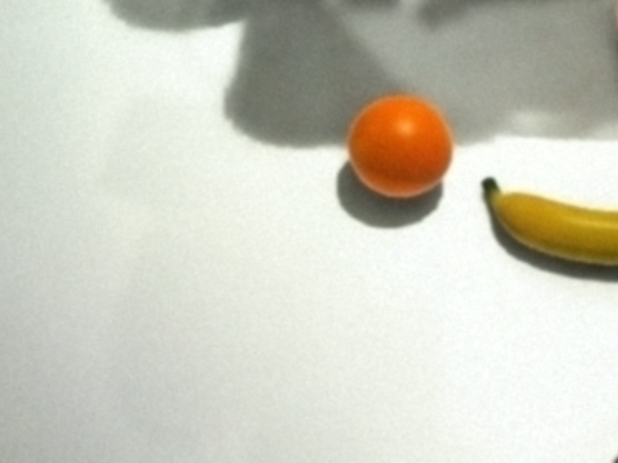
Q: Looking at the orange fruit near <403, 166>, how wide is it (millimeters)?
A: Around 72 millimeters
